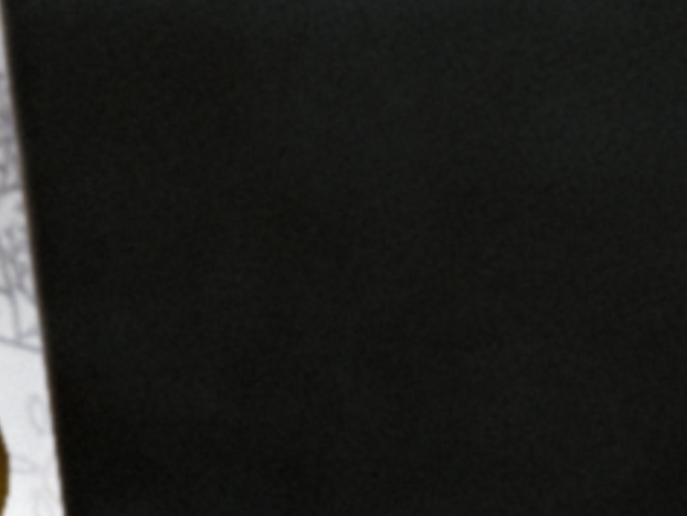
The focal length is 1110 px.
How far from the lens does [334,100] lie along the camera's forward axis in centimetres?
8.5

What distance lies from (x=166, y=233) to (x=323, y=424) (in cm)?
2.0

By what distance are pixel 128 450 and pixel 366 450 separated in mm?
20

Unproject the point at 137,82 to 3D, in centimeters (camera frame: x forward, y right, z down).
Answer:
(8.6, -1.5, -1.3)

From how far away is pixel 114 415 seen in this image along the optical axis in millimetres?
95

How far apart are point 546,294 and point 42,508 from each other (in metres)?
0.077

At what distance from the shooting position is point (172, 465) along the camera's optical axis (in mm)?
96

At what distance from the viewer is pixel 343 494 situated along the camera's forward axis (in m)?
0.095

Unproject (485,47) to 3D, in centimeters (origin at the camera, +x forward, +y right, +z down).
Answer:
(8.2, 1.1, -1.6)

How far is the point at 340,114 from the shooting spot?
85 millimetres

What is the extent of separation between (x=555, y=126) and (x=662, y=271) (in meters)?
0.014

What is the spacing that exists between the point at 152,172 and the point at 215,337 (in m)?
0.014

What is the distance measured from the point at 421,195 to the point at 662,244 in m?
0.019

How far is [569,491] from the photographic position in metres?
0.092

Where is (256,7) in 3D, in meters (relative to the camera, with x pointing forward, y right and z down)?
(0.084, -0.006, -0.019)

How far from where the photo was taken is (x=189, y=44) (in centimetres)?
8.5

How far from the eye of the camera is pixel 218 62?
0.085m

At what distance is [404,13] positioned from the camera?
3.25 inches
